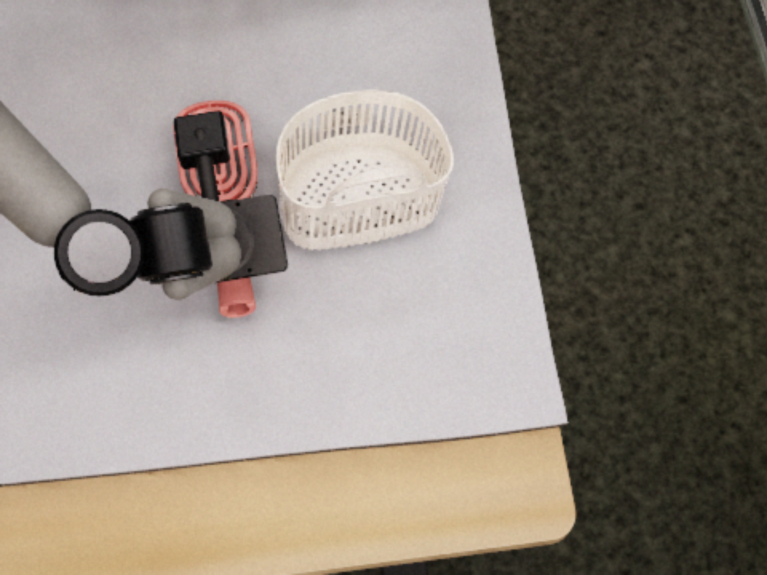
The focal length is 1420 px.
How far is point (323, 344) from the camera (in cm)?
131.5
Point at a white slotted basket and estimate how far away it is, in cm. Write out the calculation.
Position in the image: (329, 150)
Endpoints: (278, 177), (453, 155)
Apparent span = √((453 − 278)² + (177 − 155)²) = 176 px
True span ≈ 17.0 cm
Depth = focal length × true span / apparent span = 1420 × 17.0 / 176 = 137.2 cm
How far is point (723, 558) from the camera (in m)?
2.00
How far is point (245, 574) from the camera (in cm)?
124.0
